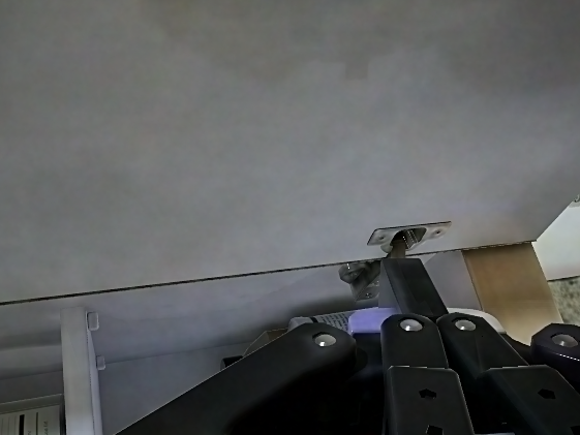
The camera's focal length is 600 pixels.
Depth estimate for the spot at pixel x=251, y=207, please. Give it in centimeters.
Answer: Approx. 35.7 centimeters.
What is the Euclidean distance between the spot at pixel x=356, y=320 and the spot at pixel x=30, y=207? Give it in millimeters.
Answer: Approx. 228 millimeters.
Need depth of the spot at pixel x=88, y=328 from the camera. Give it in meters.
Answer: Approx. 0.463 meters.
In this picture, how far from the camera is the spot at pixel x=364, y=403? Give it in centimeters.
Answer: Approx. 11.9 centimeters.
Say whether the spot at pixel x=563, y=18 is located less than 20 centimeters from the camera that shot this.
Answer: Nope.
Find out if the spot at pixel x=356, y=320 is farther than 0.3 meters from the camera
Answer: Nope.
